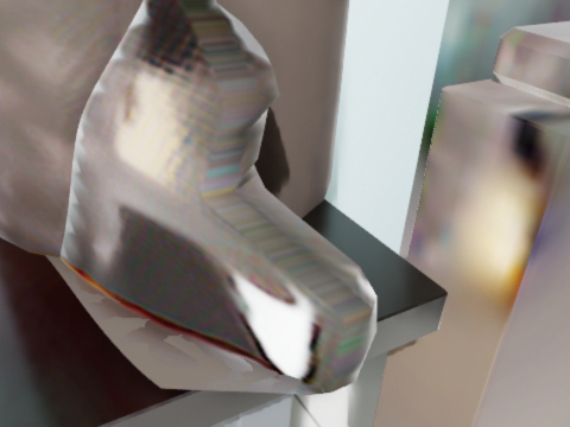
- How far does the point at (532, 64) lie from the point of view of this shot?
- 306 mm
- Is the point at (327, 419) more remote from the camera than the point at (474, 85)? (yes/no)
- yes
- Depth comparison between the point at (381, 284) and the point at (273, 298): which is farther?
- the point at (381, 284)
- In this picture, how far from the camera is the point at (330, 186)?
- 1018 mm
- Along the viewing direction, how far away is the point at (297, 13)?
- 282 mm
